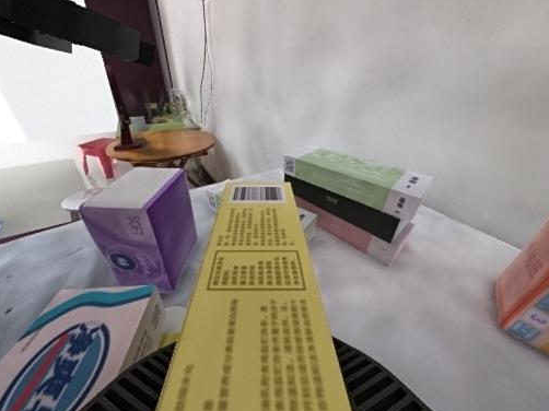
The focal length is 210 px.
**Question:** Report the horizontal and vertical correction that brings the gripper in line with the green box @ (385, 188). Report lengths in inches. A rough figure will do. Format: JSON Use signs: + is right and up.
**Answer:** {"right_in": 6, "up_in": 2}

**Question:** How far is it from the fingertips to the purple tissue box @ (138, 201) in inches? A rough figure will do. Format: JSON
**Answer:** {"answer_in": 7}

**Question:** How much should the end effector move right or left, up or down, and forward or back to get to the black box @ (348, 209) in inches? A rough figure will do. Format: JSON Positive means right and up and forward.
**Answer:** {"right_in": 5, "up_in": 0, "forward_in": 9}

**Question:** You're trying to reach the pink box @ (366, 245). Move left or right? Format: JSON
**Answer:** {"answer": "right"}

